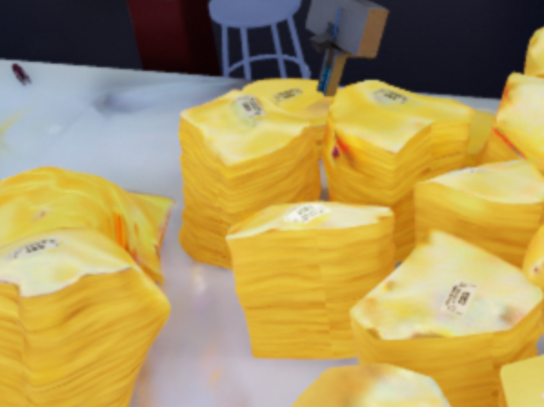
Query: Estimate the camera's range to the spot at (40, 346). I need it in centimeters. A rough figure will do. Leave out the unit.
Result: 100
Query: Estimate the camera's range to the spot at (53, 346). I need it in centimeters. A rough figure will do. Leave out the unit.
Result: 100
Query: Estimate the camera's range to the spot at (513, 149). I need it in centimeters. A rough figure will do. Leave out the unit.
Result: 112
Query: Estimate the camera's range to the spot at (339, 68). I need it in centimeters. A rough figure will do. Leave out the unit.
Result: 141
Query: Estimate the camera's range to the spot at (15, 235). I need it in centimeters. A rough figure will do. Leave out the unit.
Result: 119
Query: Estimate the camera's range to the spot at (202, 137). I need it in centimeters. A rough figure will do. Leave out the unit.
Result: 118
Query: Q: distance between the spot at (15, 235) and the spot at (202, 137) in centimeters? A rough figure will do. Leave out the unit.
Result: 28
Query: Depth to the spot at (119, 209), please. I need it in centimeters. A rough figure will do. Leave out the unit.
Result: 129
